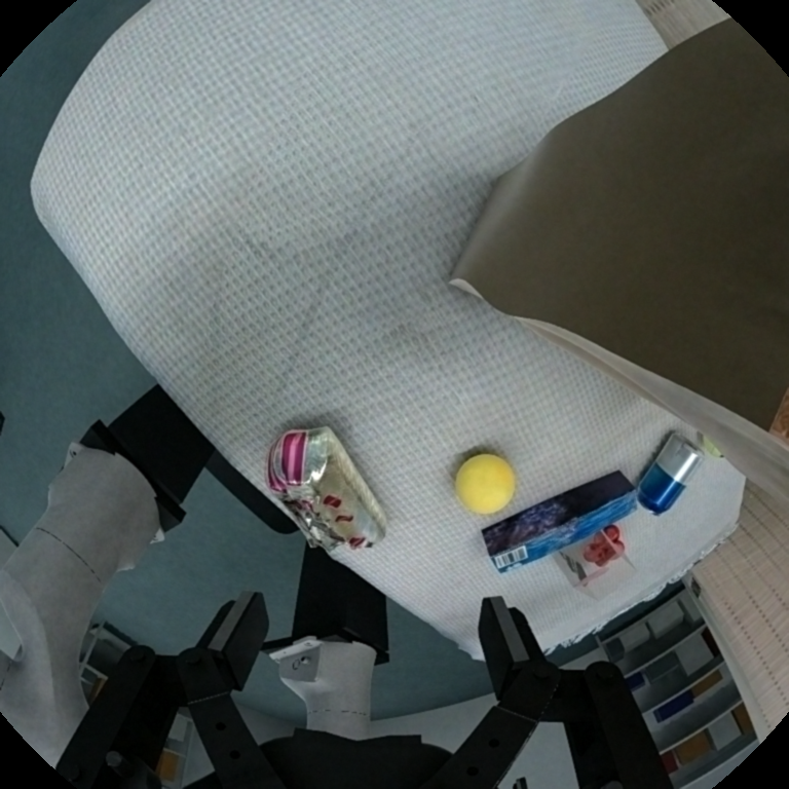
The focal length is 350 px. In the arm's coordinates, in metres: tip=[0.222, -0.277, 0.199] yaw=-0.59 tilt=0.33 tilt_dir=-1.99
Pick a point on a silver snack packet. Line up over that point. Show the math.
Silver snack packet: pixel (323, 462)
Going straight down, the gripper lands at: (370, 383)
Error right in the image ≈ -0.042 m
Error up in the image ≈ -0.049 m
Image right, in the arm's axes = (cos(yaw), sin(yaw)) = (cos(-0.59), sin(-0.59)) = (0.831, -0.556)
Image up, in the arm's axes = (-sin(yaw), cos(yaw)) = (0.556, 0.831)
Move = error right · image right + error up · image up = -0.042 · (0.831, -0.556) + (-0.049) · (0.556, 0.831) = (-0.062, -0.017) m
Target = tip + move = (0.222, -0.277) + (-0.062, -0.017) = (0.160, -0.294) m
Distance to move = √((-0.062)² + (-0.017)²) = 0.064 m
Lined up already (within 0.02 m)? 0.064 ≥ 0.02, so no
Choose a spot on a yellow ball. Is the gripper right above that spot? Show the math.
Yellow ball: pixel (488, 490)
Going straight down, the gripper lands at: (370, 383)
Error right in the image ≈ 0.111 m
Error up in the image ≈ -0.090 m
Image right, in the arm's axes = (cos(yaw), sin(yaw)) = (cos(-0.59), sin(-0.59)) = (0.831, -0.556)
Image up, in the arm's axes = (-sin(yaw), cos(yaw)) = (0.556, 0.831)
Move = error right · image right + error up · image up = 0.111 · (0.831, -0.556) + (-0.090) · (0.556, 0.831) = (0.042, -0.137) m
Target = tip + move = (0.222, -0.277) + (0.042, -0.137) = (0.264, -0.414) m
Distance to move = √(0.042² + (-0.137)²) = 0.143 m
Lined up (within 0.02 m)? 0.143 ≥ 0.02, so no
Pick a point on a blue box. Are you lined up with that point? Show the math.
Blue box: pixel (580, 518)
Going straight down, the gripper lands at: (370, 383)
Error right in the image ≈ 0.250 m
Error up in the image ≈ -0.163 m
Image right, in the arm's axes = (cos(yaw), sin(yaw)) = (cos(-0.59), sin(-0.59)) = (0.831, -0.556)
Image up, in the arm's axes = (-sin(yaw), cos(yaw)) = (0.556, 0.831)
Move = error right · image right + error up · image up = 0.250 · (0.831, -0.556) + (-0.163) · (0.556, 0.831) = (0.117, -0.274) m
Target = tip + move = (0.222, -0.277) + (0.117, -0.274) = (0.339, -0.551) m
Distance to move = √(0.117² + (-0.274)²) = 0.298 m
Lined up (within 0.02 m)? 0.298 ≥ 0.02, so no
